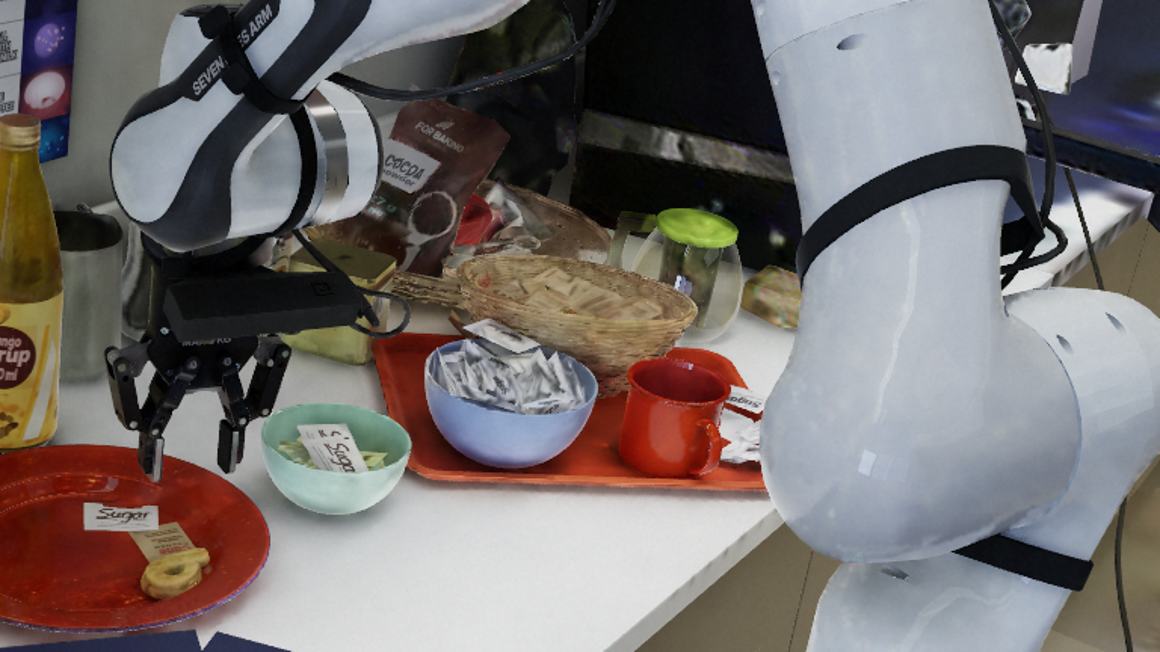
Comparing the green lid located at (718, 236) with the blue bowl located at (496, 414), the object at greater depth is the green lid.
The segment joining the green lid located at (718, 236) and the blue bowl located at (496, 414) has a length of 43 cm.
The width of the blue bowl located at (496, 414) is 15 cm.
